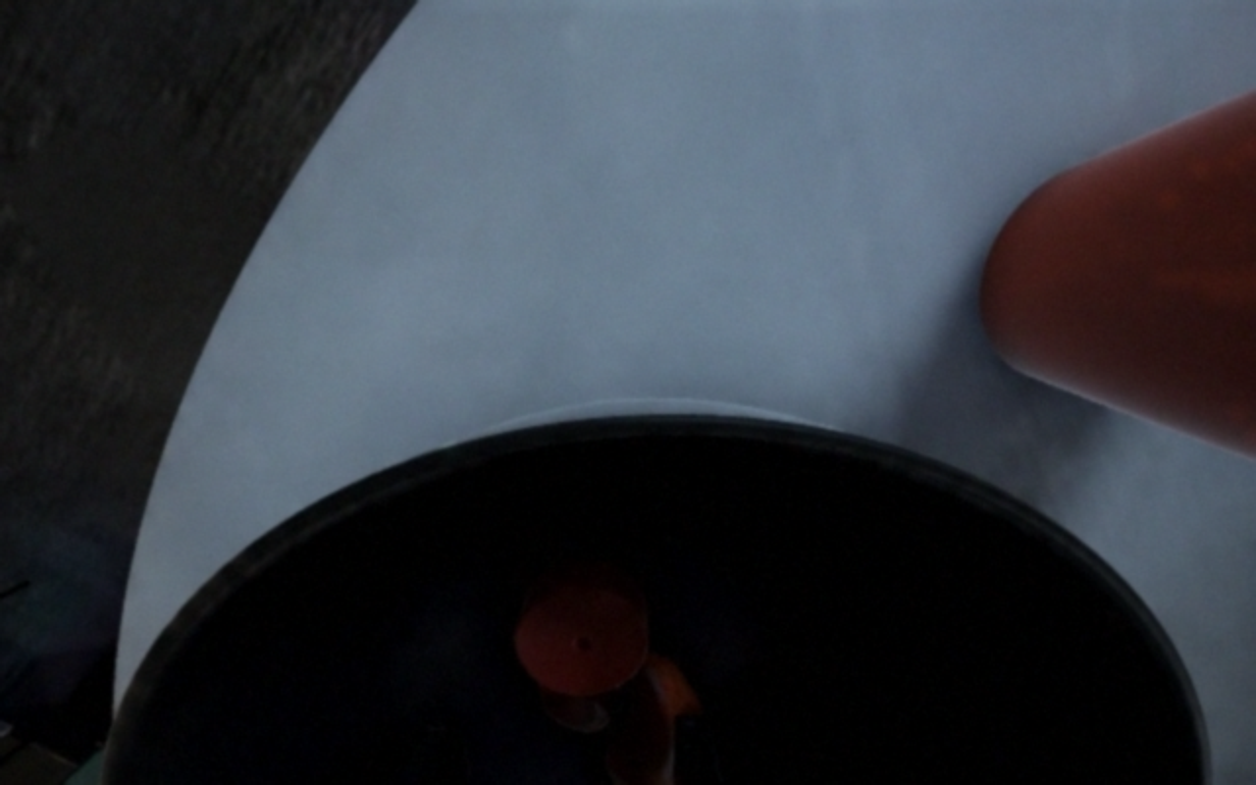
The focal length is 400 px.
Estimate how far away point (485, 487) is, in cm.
10.0
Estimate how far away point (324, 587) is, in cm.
7.9
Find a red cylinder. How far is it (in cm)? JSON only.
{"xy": [568, 636], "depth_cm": 11.1}
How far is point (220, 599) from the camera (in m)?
0.049
